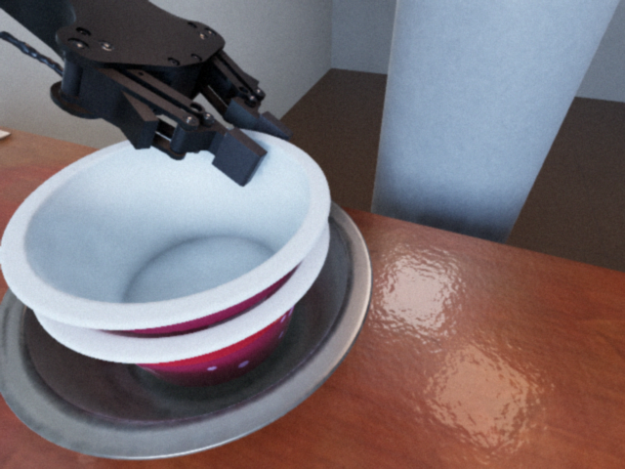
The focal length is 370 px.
**What distance separates point <270, 406> from the camera?
A. 6.5 cm
B. 11.5 cm
C. 3.7 cm**
B.

**What is the distance between the camera and point <186, 80>?
A. 16.7 cm
B. 11.7 cm
C. 8.2 cm**
A.

**how far is it the plastic bowl at <228, 354> to point <600, 261>
A. 304.5 cm
B. 151.0 cm
C. 214.4 cm**
B.

**What's the spatial distance between point <270, 406> and point <186, 80>?
A. 67.6 cm
B. 40.0 cm
C. 14.0 cm
D. 23.7 cm**
C.

